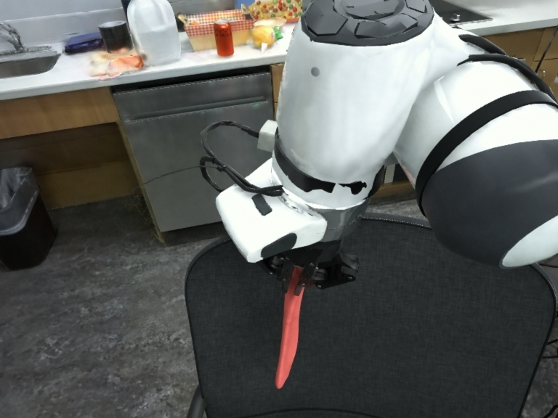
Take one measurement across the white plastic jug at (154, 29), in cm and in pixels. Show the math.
True size ≈ 16.7 cm
Opposite edges: (131, 35), (176, 25)
Size in pixels = √((176 − 131)² + (35 − 25)²) = 46 px
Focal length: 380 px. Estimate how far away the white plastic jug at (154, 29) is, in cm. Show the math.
Distance from the camera = focal length × true size ÷ size in pixels = 380 × 16.7 ÷ 46 = 138.0 cm
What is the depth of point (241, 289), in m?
0.61
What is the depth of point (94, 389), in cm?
137.0
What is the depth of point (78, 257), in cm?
190.0
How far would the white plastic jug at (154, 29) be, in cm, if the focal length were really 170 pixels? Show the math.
Distance from the camera = focal length × true size ÷ size in pixels = 170 × 16.7 ÷ 46 = 61.7 cm
